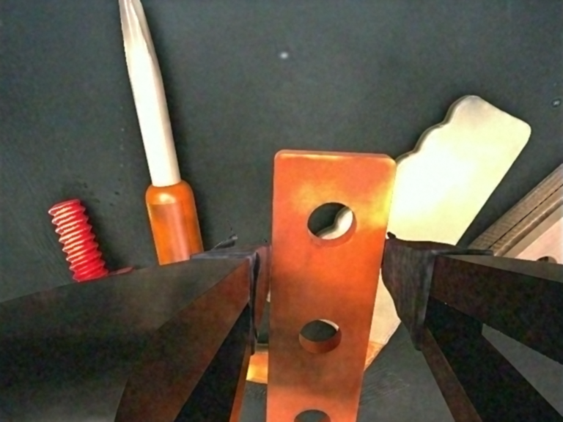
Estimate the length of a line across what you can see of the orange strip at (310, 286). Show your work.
Actual span ≈ 3.0 cm
Edges: (270, 285), (376, 289)
Span in the image = sqrt((376 - 270)^2 + (289 - 285)^2) = 106 px
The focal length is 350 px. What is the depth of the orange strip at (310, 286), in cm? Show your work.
Distance = focal length * actual span / span in the image = 350 * 3.0 / 106 = 9.9 cm
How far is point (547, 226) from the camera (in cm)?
14.5
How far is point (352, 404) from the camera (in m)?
0.114
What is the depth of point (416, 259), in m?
0.077
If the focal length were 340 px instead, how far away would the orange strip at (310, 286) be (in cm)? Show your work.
Distance = focal length * actual span / span in the image = 340 * 3.0 / 106 = 9.6 cm
